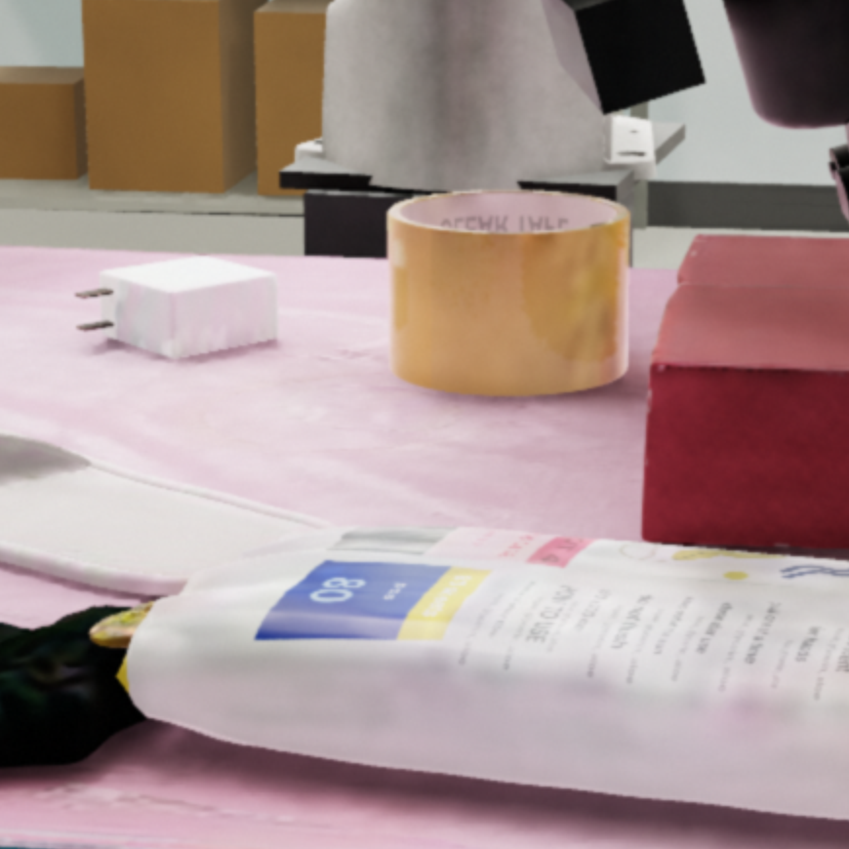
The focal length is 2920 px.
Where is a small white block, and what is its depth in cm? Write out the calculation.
Location: (161, 307)
Opposite edges: (101, 319), (276, 294)
Size in pixels = √((276 - 101)² + (319 - 294)²) = 177 px
Physical size ≈ 6.8 cm
Distance from the camera = focal length · physical size / size in pixels = 2920 · 6.8 / 177 = 112.2 cm
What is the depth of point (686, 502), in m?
0.859
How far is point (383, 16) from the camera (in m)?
1.430
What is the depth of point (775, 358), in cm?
85.3
